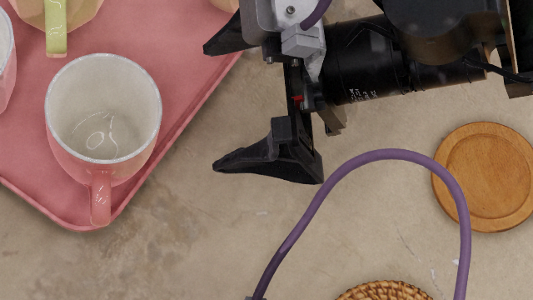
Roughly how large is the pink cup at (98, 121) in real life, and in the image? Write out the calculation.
Real size ≈ 9.5 cm
Edge pixels: (67, 173), (134, 62)
Size in pixels = √((134 - 67)² + (173 - 62)²) = 130 px
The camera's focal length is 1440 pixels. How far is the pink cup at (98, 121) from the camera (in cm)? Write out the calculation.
Distance = focal length · real size / size in pixels = 1440 · 9.5 / 130 = 105.2 cm
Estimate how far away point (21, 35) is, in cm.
112.7
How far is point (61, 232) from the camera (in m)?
1.090
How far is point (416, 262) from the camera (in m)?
1.119
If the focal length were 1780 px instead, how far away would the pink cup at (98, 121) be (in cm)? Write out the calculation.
Distance = focal length · real size / size in pixels = 1780 · 9.5 / 130 = 130.1 cm
